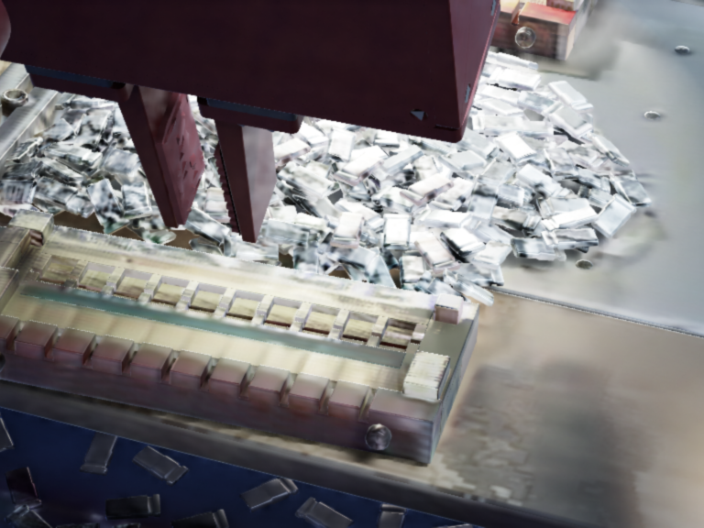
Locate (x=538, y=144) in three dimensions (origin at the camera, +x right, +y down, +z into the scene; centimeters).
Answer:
(6.3, -4.1, 83.3)

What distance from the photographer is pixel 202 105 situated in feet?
2.049

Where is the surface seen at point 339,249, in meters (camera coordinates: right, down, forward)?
(-0.004, -0.004, 0.765)

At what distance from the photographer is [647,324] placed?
0.763 m

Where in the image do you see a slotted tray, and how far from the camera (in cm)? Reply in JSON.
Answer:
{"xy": [258, 348], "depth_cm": 71.7}

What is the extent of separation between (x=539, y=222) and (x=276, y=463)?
0.136m

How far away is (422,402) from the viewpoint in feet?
2.289

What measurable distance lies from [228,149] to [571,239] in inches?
6.39

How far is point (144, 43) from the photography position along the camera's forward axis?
1.972ft

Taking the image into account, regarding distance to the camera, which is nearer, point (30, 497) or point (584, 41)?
point (30, 497)

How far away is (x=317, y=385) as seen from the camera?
702 millimetres

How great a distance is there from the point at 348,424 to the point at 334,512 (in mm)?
75

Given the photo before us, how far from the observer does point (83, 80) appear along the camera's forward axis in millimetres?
629

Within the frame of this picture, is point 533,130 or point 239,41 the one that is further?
point 533,130

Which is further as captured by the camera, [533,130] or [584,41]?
[584,41]

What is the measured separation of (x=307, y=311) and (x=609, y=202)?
0.403 ft

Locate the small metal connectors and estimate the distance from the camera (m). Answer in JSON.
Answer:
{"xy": [17, 489], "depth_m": 0.774}

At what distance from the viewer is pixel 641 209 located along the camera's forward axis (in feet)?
2.675

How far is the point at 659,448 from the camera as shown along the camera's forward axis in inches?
28.02
